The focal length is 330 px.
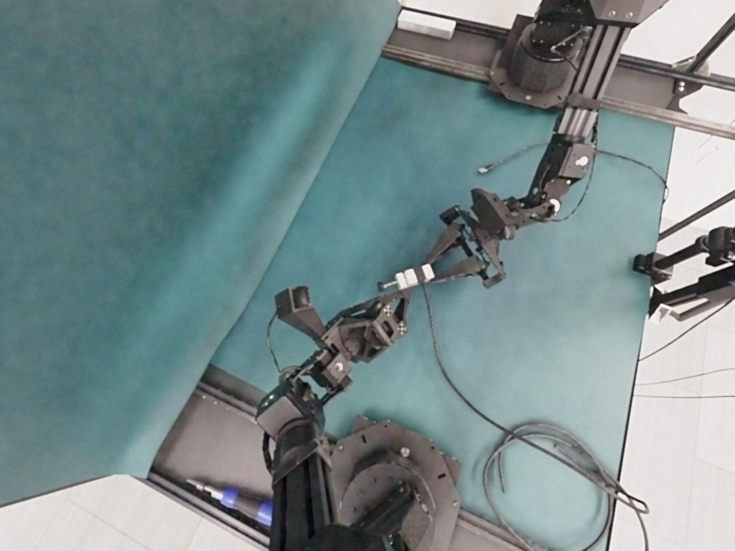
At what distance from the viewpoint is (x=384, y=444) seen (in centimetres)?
52.9

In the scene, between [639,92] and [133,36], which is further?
[639,92]

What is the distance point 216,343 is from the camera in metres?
0.609

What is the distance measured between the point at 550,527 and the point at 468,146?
2.366ft

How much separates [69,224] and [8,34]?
15.8cm

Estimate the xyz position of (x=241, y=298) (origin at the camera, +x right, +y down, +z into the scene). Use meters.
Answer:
(-0.242, 0.043, 0.641)

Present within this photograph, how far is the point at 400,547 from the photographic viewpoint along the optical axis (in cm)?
31.0

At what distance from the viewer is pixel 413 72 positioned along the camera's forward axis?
83.6 cm

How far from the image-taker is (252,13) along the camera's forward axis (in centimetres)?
46.0

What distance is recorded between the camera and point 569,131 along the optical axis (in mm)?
481

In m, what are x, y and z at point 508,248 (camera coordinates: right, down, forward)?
(0.281, -0.054, 0.665)

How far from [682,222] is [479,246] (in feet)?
3.575

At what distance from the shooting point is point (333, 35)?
2.223ft

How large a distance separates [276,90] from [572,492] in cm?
81.1

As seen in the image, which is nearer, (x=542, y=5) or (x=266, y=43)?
(x=266, y=43)

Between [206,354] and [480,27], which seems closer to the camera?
[206,354]

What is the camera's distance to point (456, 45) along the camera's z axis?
33.98 inches
